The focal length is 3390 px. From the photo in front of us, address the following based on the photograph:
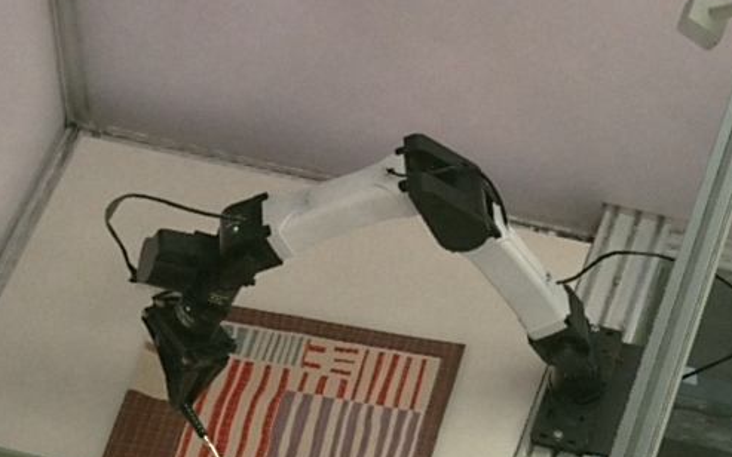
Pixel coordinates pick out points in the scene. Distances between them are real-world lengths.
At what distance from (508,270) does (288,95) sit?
0.572 m

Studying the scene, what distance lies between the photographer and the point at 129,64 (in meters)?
4.490

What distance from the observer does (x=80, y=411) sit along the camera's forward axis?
4.195 meters

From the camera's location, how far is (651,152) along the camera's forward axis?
14.071ft

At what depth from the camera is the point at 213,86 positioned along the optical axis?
4.468 metres

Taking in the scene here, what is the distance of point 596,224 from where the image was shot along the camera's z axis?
4.422m

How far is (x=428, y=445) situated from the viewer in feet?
13.577

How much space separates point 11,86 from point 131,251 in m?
0.261

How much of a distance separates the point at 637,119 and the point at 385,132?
0.359 m

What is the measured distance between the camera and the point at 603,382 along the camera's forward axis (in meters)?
4.165

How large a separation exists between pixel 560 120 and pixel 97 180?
24.58 inches

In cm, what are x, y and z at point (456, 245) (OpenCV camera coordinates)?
(10.4, 2.0, 390.5)

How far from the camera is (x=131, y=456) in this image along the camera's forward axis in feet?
13.585

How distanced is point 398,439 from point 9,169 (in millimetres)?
655

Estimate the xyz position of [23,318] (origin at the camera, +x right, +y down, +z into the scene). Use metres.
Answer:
(-0.434, 0.114, 4.300)

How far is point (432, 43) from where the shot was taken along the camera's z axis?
168.17 inches

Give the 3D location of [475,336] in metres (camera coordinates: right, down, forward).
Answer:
(0.138, 0.135, 4.259)

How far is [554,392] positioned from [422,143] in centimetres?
43.7
